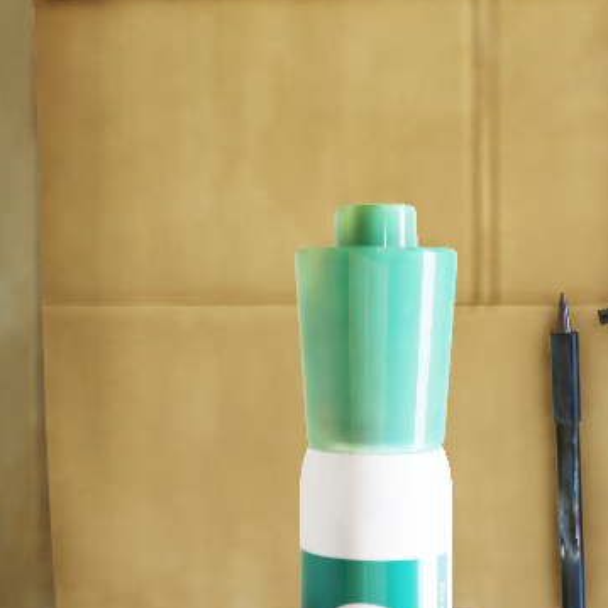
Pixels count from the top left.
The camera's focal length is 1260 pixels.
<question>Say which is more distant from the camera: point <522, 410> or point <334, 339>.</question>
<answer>point <522, 410></answer>
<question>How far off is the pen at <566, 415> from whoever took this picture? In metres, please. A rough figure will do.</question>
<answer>0.44</answer>
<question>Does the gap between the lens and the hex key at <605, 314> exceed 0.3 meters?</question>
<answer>yep</answer>
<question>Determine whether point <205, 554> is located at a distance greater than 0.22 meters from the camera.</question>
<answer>yep</answer>
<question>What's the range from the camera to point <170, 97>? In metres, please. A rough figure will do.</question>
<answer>0.46</answer>
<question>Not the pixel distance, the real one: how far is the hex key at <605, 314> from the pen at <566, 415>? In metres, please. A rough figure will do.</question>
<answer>0.04</answer>
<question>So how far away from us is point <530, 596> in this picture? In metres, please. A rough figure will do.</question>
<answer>0.45</answer>
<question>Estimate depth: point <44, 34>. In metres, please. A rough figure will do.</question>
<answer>0.47</answer>
